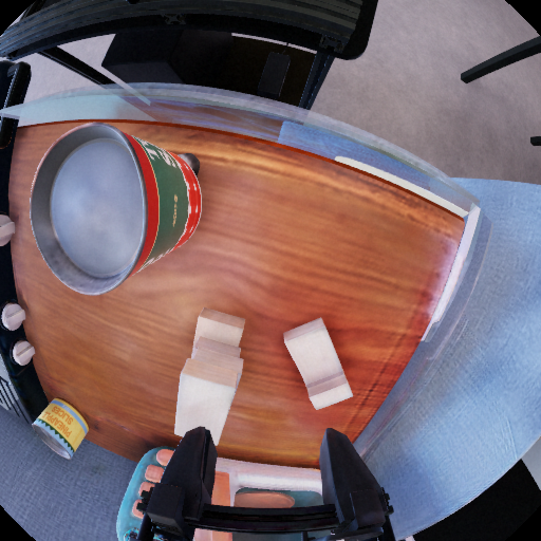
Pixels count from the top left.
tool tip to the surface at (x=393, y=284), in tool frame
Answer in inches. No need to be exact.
4in to the right, 2in up and 3in forward.
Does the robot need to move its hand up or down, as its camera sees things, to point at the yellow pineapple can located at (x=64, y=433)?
Down.
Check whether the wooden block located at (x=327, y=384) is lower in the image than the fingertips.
No.
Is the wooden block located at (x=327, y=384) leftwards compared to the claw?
No.
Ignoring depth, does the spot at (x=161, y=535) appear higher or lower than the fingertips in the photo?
Lower.
